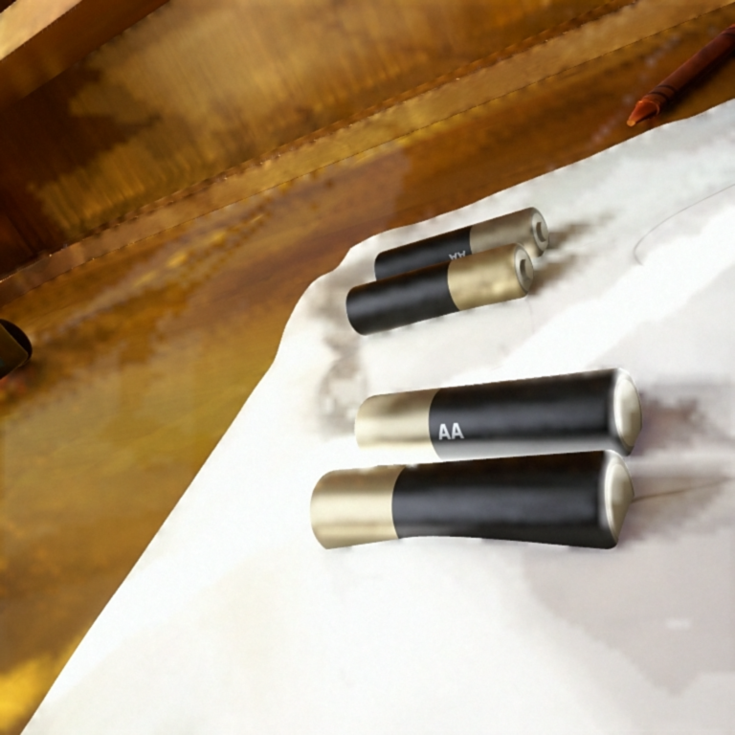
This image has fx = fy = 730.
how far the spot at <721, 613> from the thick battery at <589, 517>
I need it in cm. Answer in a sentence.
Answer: In the real scene, the spot at <721, 613> and the thick battery at <589, 517> are separated by 1.8 cm, point to point.
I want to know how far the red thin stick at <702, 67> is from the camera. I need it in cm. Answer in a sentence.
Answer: In this image, the depth of the red thin stick at <702, 67> is roughly 26.9 cm.
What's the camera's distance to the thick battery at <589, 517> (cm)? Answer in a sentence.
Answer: Seen from the camera, the thick battery at <589, 517> lies at a depth of 9.1 cm.
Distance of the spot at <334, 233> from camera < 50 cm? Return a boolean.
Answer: True
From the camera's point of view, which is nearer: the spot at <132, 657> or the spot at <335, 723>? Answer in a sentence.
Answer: Of the spot at <132, 657> and the spot at <335, 723>, the one in front from the camera's view is the spot at <335, 723>.
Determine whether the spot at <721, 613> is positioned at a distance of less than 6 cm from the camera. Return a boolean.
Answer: False
